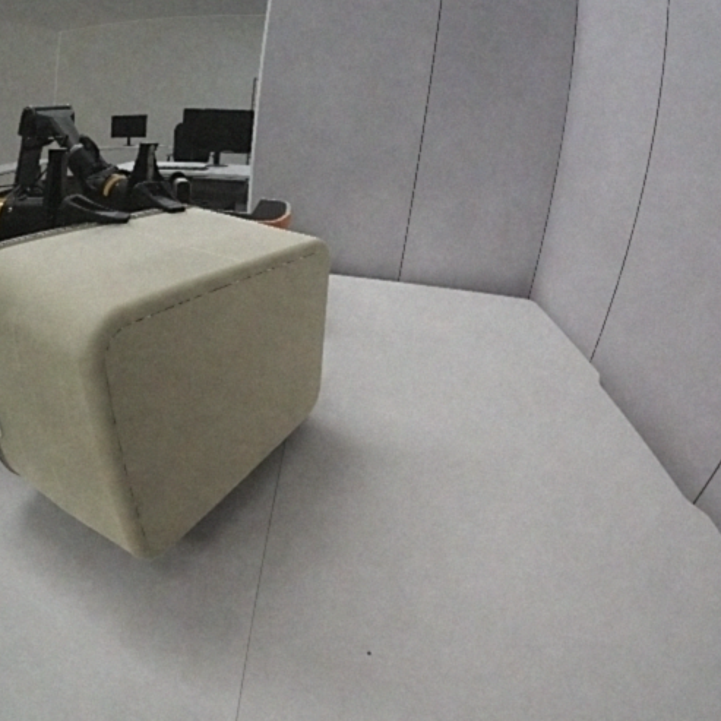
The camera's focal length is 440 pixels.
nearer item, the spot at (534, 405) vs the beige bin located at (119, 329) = the beige bin located at (119, 329)
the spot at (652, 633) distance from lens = 320 millimeters
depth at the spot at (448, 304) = 1031 millimeters
